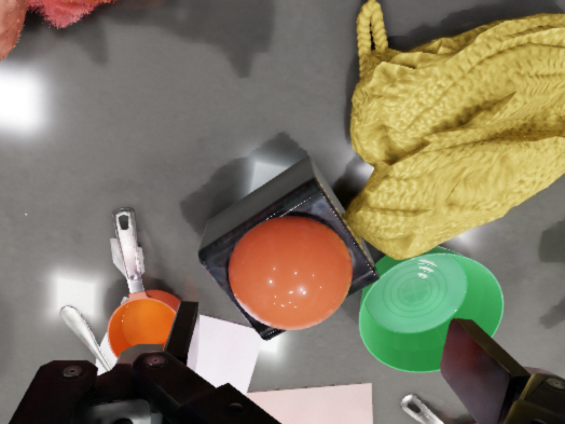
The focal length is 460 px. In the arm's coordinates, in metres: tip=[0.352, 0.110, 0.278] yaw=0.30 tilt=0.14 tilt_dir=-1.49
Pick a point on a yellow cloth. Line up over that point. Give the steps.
Yellow cloth: pixel (432, 111)
Going straight down, the gripper lands at: (287, 161)
Offset right in the picture ≈ 0.093 m
Offset up in the picture ≈ 0.053 m
Picture right, in the arm's axes = (cos(yaw), sin(yaw)) = (cos(0.30), sin(0.30)) = (0.955, 0.296)
Picture up, in the arm's axes = (-sin(yaw), cos(yaw)) = (-0.296, 0.955)
Move = offset right · picture right + offset up · picture up = 0.093 · (0.955, 0.296) + 0.053 · (-0.296, 0.955) = (0.073, 0.078) m
Target = tip + move = (0.352, 0.110) + (0.073, 0.078) = (0.425, 0.188) m
Distance to move = √(0.073² + 0.078²) = 0.107 m
Already lined up (within 0.02 m)? 0.107 ≥ 0.02, so no
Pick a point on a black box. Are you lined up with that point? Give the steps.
Black box: pixel (285, 241)
Going straight down, the gripper lands at: (287, 161)
Offset right in the picture ≈ -0.003 m
Offset up in the picture ≈ -0.028 m
Picture right, in the arm's axes = (cos(yaw), sin(yaw)) = (cos(0.30), sin(0.30)) = (0.955, 0.296)
Picture up, in the arm's axes = (-sin(yaw), cos(yaw)) = (-0.296, 0.955)
Move = offset right · picture right + offset up · picture up = -0.003 · (0.955, 0.296) + (-0.028) · (-0.296, 0.955) = (0.005, -0.028) m
Target = tip + move = (0.352, 0.110) + (0.005, -0.028) = (0.357, 0.082) m
Distance to move = √(0.005² + (-0.028)²) = 0.028 m
Lined up (within 0.02 m)? 0.028 ≥ 0.02, so no
